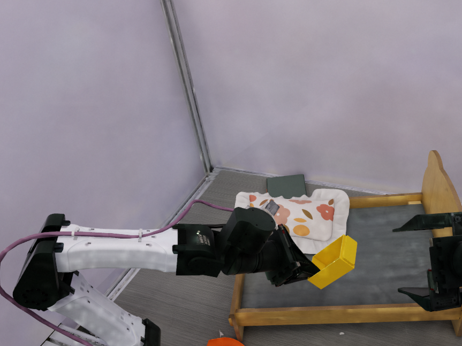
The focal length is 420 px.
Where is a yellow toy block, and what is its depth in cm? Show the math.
Position in the image: (341, 261)
Opposite edges: (308, 280), (356, 245)
Apparent size = √((356 − 308)² + (280 − 245)²) = 59 px
Real size ≈ 11.5 cm
Depth = focal length × real size / apparent size = 420 × 11.5 / 59 = 81.9 cm
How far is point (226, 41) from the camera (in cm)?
122.5
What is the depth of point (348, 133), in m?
1.257
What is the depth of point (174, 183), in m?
1.412
